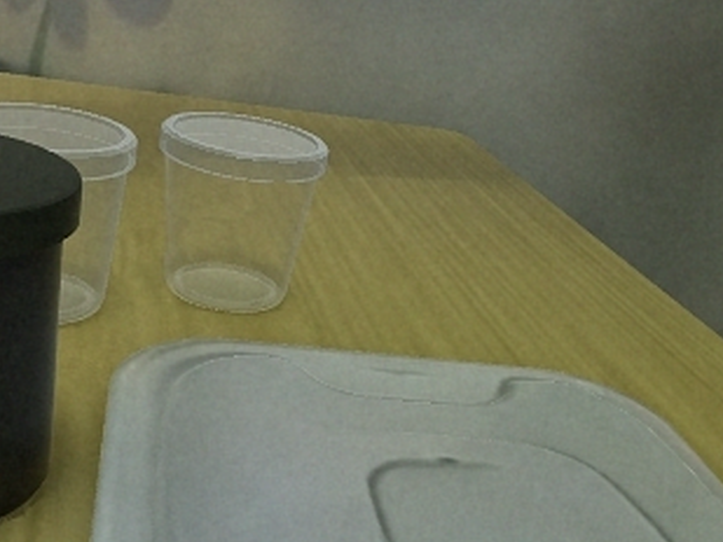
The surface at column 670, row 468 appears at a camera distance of 26.3 cm.
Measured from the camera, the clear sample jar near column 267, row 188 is 31.6 cm away.
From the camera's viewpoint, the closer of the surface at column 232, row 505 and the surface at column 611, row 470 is the surface at column 232, row 505.
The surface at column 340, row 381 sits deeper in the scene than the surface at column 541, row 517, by 5.1 cm.
